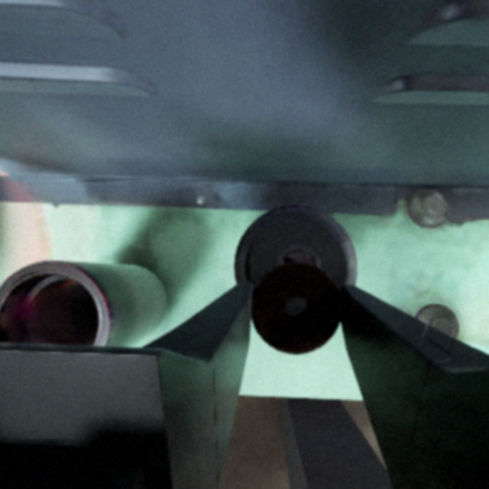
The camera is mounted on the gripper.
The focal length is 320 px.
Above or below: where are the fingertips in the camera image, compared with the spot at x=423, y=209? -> below
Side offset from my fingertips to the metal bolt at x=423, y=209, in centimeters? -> right 9.8
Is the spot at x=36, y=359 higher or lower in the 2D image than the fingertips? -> lower
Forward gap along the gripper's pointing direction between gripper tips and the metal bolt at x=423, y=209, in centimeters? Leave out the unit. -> 12.1
